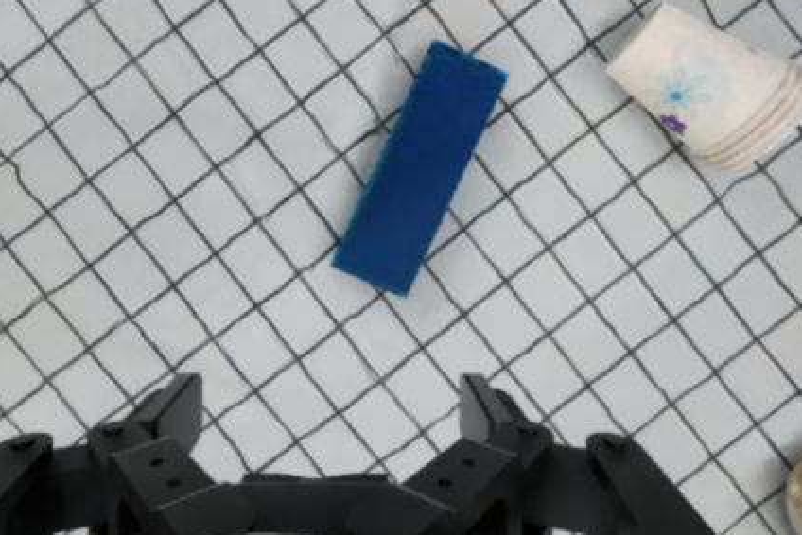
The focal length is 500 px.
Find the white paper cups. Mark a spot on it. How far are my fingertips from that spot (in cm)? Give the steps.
Where the fingertips would meet: at (331, 394), depth ~ 17.4 cm
White paper cups: at (693, 67), depth ~ 29.6 cm
Forward = object depth - fingertip depth = 29.6 - 17.4 = 12.2 cm
Right of the fingertips ~ 20.6 cm
Down from the fingertips ~ -14.5 cm
Straight-line distance = sqrt(forward**2 + right**2 + down**2) = sqrt(12.2**2 + 20.6**2 + (-14.5)**2) = 28.0 cm
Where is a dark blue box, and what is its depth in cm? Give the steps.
Position in the image: (417, 144)
Edge pixels: (368, 281), (471, 57)
Size in pixels = sqrt((471 - 368)**2 + (281 - 57)**2) = 247 px
Real size ~ 15.6 cm
Depth = focal length * real size / size in pixels = 500 * 15.6 / 247 = 31.6 cm
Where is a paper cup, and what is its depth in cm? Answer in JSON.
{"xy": [784, 116], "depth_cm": 28.2}
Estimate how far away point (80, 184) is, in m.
0.356
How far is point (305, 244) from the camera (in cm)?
35.5
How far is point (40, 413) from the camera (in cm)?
35.9
